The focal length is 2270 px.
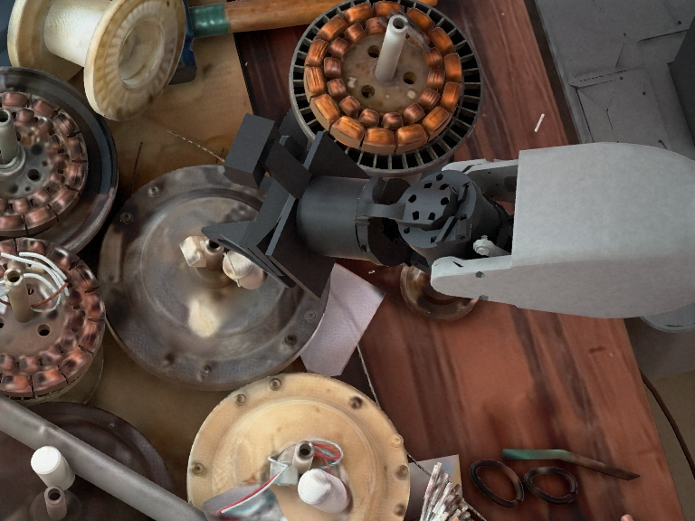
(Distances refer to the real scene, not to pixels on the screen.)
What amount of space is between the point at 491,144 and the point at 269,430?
0.352 m

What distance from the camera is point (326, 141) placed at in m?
1.628

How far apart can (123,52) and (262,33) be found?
0.487ft

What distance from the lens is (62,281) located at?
179.5 cm

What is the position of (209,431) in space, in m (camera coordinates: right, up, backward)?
(-0.111, -0.138, -1.833)

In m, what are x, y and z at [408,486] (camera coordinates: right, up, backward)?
(0.049, -0.182, -1.832)

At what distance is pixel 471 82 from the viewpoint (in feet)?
5.973

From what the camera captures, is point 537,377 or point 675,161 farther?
point 537,377

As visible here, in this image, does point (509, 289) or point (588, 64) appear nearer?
point (509, 289)

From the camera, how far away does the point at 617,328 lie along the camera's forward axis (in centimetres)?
193.7

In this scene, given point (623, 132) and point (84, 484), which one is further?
point (623, 132)

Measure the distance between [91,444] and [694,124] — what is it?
3.202 feet

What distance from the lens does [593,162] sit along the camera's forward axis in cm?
151.8

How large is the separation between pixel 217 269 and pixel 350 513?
0.225 m

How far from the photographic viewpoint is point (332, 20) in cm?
179.4

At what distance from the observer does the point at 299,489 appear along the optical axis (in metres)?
1.764

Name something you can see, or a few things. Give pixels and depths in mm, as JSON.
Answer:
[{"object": "cream motor housing", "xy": [329, 457], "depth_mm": 1780}, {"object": "copper wound stator", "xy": [433, 80], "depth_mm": 1786}]

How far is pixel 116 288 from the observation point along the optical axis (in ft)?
6.093
